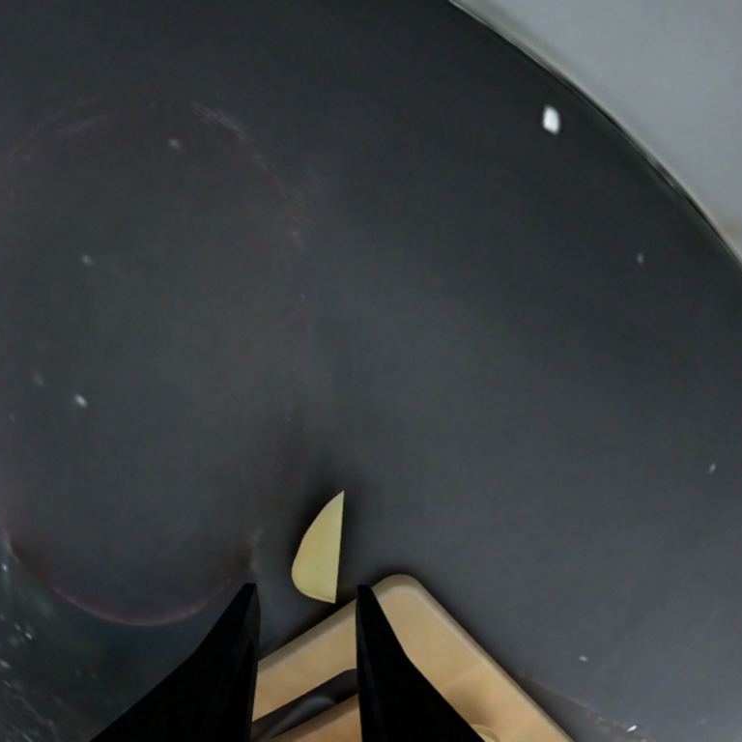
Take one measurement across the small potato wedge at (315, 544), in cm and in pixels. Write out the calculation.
True size: about 1.5 cm
Edge pixels: (300, 543), (339, 547)
Size in the image = sqrt((339 - 300)^2 + (547 - 543)^2) = 39 px
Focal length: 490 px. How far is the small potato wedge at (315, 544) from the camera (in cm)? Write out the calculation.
Depth = focal length * true size / size in the image = 490 * 1.5 / 39 = 18.8 cm
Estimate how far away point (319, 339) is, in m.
0.176
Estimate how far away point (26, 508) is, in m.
0.180
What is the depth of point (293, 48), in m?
0.168
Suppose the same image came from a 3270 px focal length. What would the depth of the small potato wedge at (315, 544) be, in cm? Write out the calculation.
Depth = focal length * true size / size in the image = 3270 * 1.5 / 39 = 125.8 cm
